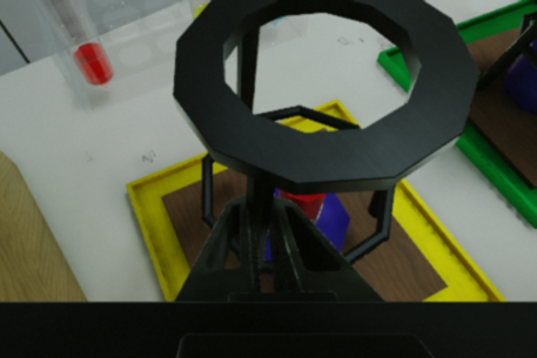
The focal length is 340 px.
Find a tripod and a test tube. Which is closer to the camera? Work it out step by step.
Tripod: pixel (257, 148), depth ≈ 9.3 cm
Test tube: pixel (67, 13), depth ≈ 25.1 cm
Compare the depths: 9.3 < 25.1
Answer: tripod
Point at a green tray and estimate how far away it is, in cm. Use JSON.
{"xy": [471, 152], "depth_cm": 27.6}
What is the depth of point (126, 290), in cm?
24.4
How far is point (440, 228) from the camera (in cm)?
24.4
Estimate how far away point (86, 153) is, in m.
0.305
